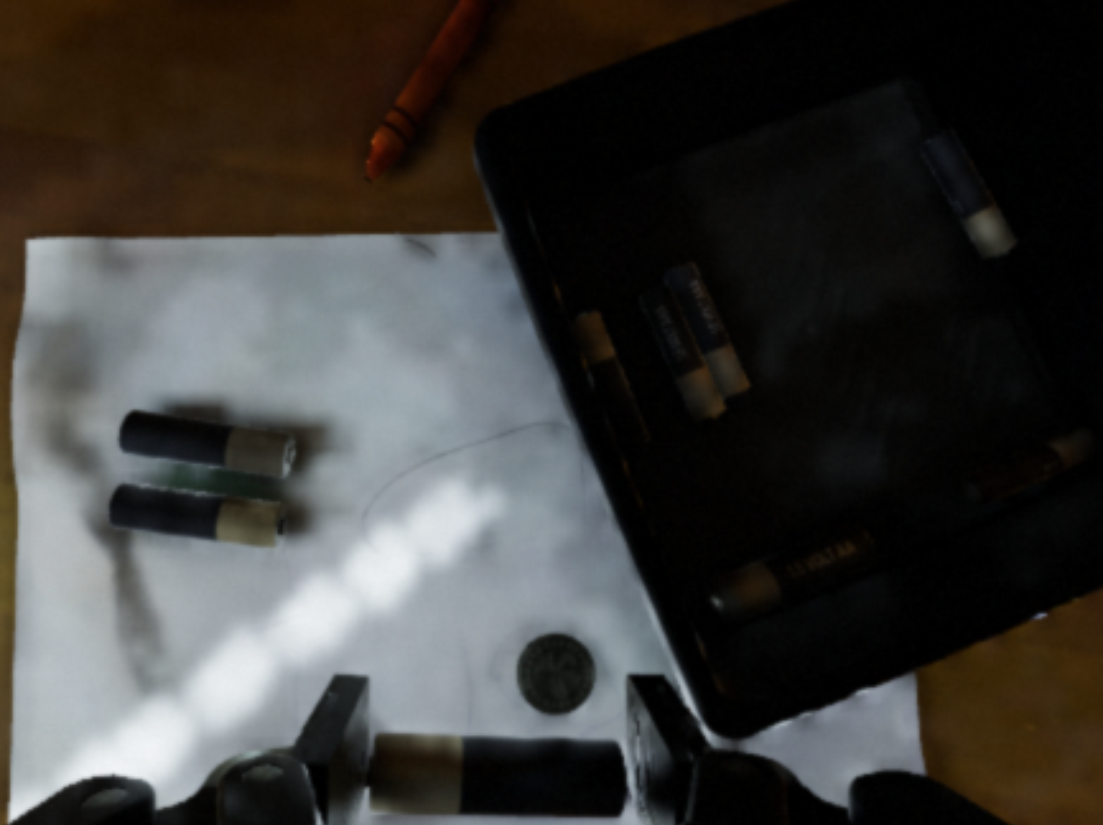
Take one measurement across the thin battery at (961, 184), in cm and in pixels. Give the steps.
Physical size ≈ 4.3 cm
Edges: (935, 137), (1003, 256)
Size in pixels = √((1003 − 935)² + (256 − 137)²) = 137 px
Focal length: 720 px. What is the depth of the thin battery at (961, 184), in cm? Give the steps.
Depth = focal length × physical size / size in pixels = 720 × 4.3 / 137 = 22.6 cm
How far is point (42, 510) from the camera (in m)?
0.220
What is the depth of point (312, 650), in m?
0.221
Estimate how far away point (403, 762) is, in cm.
13.4
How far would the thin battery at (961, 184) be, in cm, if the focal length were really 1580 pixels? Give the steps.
Depth = focal length × physical size / size in pixels = 1580 × 4.3 / 137 = 49.6 cm
